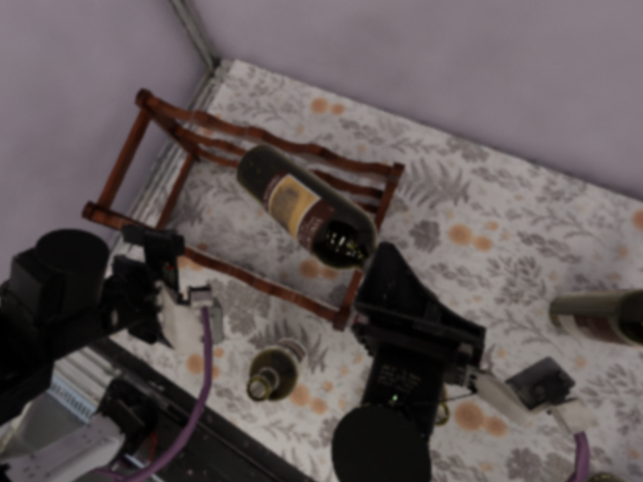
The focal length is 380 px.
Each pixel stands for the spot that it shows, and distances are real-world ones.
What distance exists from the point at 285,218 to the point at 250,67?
586 mm

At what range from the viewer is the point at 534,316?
2.508ft

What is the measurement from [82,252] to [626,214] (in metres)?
0.869

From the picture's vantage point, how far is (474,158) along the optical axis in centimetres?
81.2

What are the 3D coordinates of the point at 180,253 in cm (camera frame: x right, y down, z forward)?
(-15.3, 1.2, 38.4)

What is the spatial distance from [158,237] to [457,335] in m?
0.286

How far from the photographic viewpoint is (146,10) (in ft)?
2.143

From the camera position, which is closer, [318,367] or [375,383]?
[375,383]

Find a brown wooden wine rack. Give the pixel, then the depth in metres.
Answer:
(147, 108), 0.586 metres

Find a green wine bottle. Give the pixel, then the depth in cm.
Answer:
(299, 190), 43.8 cm

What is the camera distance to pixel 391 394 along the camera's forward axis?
32.4 cm

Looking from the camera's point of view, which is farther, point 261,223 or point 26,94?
point 261,223

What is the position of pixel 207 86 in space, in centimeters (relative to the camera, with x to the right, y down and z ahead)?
(-29.4, -38.9, 89.9)

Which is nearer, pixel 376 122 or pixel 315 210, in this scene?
pixel 315 210

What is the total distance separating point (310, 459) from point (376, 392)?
0.496 meters

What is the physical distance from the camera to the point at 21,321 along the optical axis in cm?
26.9

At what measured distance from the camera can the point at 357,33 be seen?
2.137 feet

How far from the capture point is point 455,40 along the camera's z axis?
592 mm

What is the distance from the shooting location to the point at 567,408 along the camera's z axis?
0.302 m
